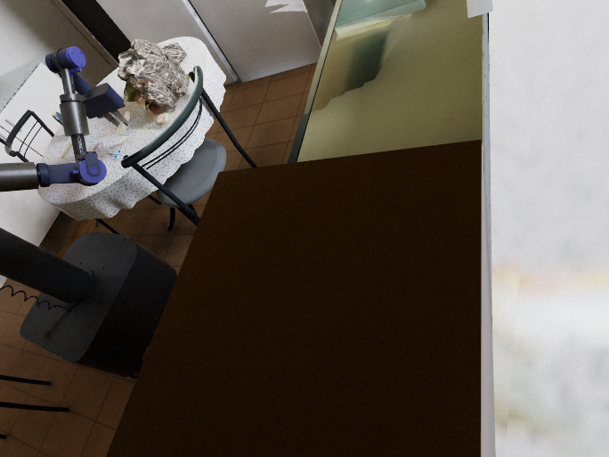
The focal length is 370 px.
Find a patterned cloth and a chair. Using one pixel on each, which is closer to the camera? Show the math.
Patterned cloth: pixel (152, 69), depth ≈ 137.8 cm
Chair: pixel (201, 181), depth ≈ 156.6 cm
Compare the depths: 137.8 < 156.6
Closer to the camera: patterned cloth
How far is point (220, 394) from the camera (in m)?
0.598
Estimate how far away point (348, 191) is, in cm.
69.0
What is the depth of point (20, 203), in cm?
252.8
